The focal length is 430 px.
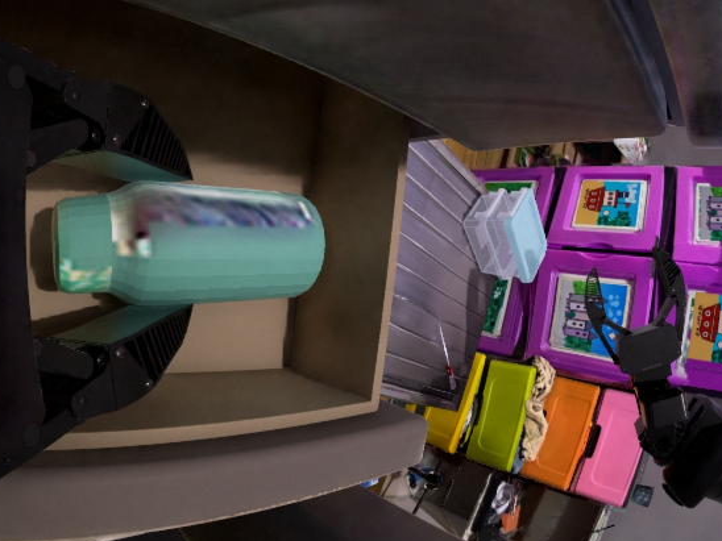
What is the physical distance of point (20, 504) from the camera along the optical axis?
86mm

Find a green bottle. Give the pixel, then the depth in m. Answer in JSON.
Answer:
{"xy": [224, 246], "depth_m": 0.162}

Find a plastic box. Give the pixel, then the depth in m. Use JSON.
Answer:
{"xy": [506, 263], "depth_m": 0.608}

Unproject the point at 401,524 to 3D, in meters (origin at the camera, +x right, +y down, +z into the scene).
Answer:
(0.041, 0.241, 0.357)

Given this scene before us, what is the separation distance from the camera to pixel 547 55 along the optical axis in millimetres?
108

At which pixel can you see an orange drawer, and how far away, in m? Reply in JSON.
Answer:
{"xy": [551, 461], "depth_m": 1.071}

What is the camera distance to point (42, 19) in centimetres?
14.0

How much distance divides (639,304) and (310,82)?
110.5 centimetres

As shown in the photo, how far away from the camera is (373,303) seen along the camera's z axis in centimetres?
21.7

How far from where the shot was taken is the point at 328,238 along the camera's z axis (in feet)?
0.811

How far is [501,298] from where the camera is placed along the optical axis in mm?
1351

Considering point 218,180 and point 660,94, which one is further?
point 218,180

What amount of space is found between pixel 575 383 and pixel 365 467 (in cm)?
114.3

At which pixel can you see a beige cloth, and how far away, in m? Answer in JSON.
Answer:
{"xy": [536, 420], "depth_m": 1.102}

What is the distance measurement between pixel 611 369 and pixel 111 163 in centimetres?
124.0

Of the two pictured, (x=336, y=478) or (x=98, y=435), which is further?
(x=336, y=478)

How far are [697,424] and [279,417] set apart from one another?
50.1 centimetres

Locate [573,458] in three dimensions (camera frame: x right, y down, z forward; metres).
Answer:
(0.606, 0.527, 1.030)

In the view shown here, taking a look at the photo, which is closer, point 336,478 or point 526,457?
point 336,478

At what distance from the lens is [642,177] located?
3.779 ft

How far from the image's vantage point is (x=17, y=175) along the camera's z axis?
6.2 centimetres

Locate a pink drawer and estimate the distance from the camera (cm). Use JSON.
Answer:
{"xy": [619, 469], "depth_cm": 94.1}
